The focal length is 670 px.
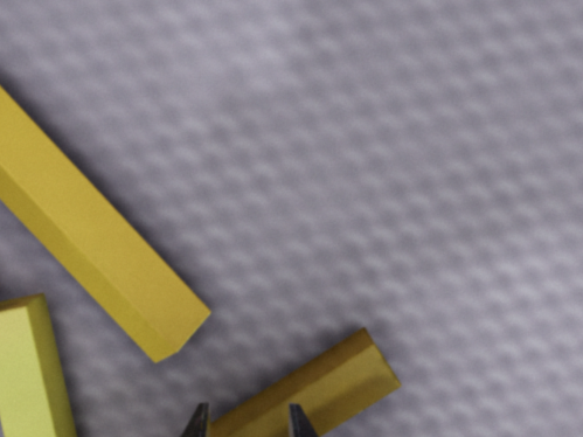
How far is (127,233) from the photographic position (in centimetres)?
19.0

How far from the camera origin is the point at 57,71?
0.639ft

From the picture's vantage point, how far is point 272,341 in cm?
21.0

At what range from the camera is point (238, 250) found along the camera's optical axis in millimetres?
205

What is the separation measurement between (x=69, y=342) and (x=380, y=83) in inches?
4.90

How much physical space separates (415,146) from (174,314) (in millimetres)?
88

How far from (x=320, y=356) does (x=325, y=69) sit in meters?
0.09

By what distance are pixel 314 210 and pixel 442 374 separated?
0.213 feet

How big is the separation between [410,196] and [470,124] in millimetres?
28

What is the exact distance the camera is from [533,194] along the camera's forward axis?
20.9 cm

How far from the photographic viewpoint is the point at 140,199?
201mm

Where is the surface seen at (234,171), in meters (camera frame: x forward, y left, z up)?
(0.202, 0.018, 0.014)

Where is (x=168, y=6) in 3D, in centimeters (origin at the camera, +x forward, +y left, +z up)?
(19.5, 3.7, 6.3)

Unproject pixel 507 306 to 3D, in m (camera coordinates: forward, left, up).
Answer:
(0.213, -0.066, -0.027)

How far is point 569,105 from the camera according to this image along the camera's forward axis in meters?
0.21

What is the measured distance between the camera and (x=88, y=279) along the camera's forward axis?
187 mm

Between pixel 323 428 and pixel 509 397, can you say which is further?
pixel 509 397

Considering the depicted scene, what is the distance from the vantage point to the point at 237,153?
202 millimetres
